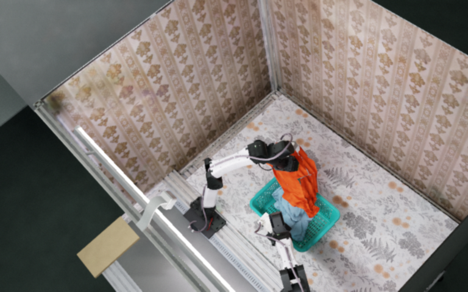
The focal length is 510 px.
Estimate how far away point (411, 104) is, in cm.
197.4
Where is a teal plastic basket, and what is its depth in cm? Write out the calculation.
Location: (334, 213)
Edge pixels: (305, 251), (329, 202)
Size in the image = √((329 − 305)² + (251 − 202)²) = 55 px
Real size ≈ 25.3 cm
Distance = focal length × real size / size in the image = 510 × 25.3 / 55 = 234.6 cm
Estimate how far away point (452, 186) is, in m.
2.149
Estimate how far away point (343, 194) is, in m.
2.403
